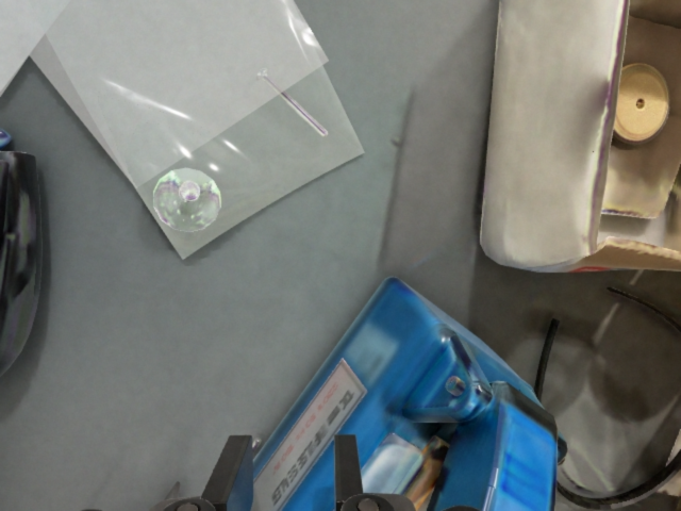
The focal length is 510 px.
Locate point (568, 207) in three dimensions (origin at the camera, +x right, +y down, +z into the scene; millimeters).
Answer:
(93, -20, 207)

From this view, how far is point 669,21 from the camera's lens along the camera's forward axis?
0.275 meters

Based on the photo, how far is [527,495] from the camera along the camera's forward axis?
0.535ft

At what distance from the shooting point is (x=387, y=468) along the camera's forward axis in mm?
206

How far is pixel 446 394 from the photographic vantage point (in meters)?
0.187

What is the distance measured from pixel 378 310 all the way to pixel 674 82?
0.200 m

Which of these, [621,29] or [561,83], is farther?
[561,83]

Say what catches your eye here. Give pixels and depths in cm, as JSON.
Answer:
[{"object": "clear bag", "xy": [262, 160], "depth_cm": 24.5}]

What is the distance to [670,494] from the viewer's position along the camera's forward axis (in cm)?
34.3

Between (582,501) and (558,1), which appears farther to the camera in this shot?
(582,501)

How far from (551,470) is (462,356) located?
4.8 cm

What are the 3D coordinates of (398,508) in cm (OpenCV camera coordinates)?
(1.4, 6.0, 12.0)

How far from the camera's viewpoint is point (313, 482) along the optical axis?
216 mm

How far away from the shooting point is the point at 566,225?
0.681 ft

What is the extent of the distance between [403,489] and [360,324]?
85 millimetres

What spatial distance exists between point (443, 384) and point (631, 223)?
186mm

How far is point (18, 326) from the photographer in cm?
21.9

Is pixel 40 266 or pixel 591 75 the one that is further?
pixel 40 266
